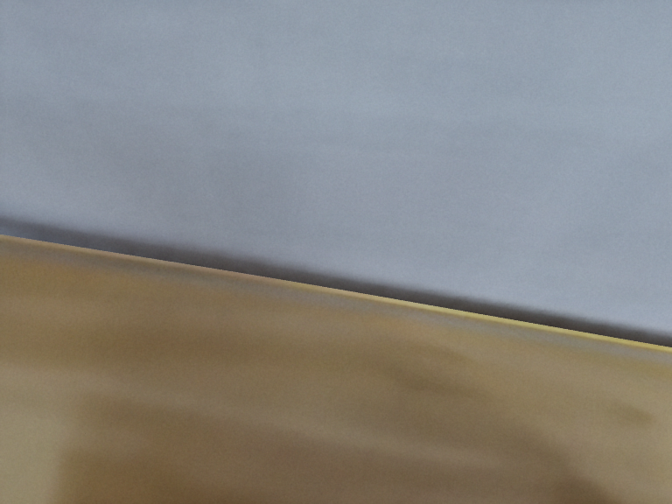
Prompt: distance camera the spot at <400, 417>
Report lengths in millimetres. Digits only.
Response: 450

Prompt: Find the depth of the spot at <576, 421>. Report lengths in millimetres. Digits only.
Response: 451

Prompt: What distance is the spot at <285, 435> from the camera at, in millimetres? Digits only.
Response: 446

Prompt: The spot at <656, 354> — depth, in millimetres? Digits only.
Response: 464

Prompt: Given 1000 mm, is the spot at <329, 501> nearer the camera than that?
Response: yes

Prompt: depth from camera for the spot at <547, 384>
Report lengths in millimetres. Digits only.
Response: 457

